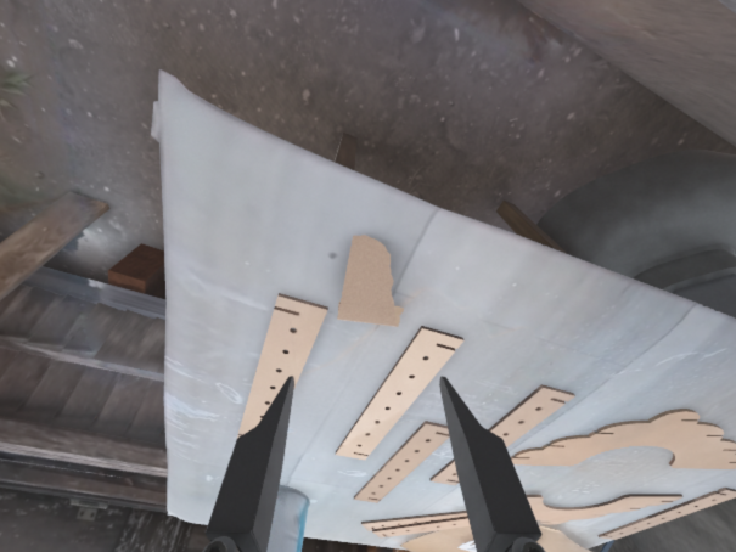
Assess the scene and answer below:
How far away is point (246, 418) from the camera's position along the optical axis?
0.279 meters

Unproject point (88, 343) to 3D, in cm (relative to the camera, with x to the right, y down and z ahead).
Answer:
(-73.9, 17.8, 77.3)

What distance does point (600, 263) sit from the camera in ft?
2.402

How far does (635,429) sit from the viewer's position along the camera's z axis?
0.972 feet

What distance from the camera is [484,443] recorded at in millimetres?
101

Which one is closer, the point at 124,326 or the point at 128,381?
the point at 128,381

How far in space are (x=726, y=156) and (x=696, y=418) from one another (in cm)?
76.2

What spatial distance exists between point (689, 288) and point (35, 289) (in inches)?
62.51

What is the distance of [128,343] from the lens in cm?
80.8

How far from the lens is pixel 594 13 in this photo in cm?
55.6

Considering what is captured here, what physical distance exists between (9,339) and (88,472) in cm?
38.0

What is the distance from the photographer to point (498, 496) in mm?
88

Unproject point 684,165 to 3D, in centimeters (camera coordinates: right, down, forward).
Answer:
(71.9, -25.1, 70.3)

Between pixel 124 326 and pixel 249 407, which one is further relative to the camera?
pixel 124 326

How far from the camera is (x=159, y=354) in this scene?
825 mm

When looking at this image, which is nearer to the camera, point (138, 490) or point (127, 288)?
point (138, 490)

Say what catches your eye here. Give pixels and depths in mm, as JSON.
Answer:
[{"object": "brown holed strip", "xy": [515, 421], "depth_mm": 286}, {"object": "brown torn paper scrap", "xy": [375, 307], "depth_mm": 175}]

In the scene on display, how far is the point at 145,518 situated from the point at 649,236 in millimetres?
1344
